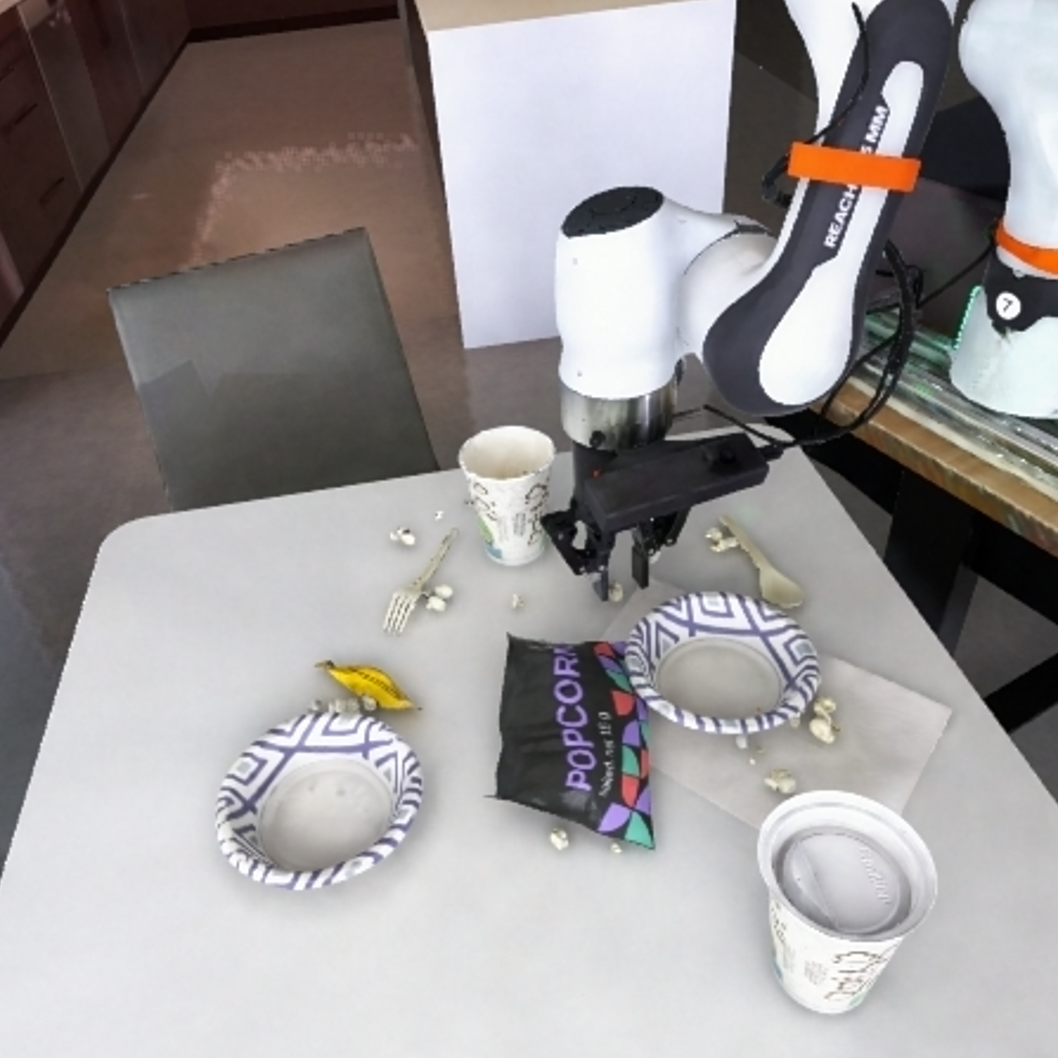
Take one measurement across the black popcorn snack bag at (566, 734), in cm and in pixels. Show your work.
Real span ~ 11.3 cm
Edges: (499, 725), (648, 747)
Apparent span = sqrt((648 - 499)**2 + (747 - 725)**2) = 151 px
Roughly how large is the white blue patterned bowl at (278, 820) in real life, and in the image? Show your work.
Real span ~ 14.4 cm
Edges: (246, 873), (390, 729)
Apparent span = sqrt((390 - 246)**2 + (873 - 729)**2) = 204 px
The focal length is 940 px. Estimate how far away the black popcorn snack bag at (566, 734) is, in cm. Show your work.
Distance from the camera = focal length * real span / apparent span = 940 * 11.3 / 151 = 70.3 cm
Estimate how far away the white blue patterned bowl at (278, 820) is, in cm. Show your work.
Distance from the camera = focal length * real span / apparent span = 940 * 14.4 / 204 = 66.4 cm
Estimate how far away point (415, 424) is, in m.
1.56
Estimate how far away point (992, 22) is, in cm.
80.7
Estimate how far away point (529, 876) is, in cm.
65.9
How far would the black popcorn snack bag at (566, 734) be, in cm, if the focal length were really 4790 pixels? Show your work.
Distance from the camera = focal length * real span / apparent span = 4790 * 11.3 / 151 = 358.5 cm
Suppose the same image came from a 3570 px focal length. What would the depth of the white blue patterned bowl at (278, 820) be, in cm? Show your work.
Distance from the camera = focal length * real span / apparent span = 3570 * 14.4 / 204 = 252.0 cm
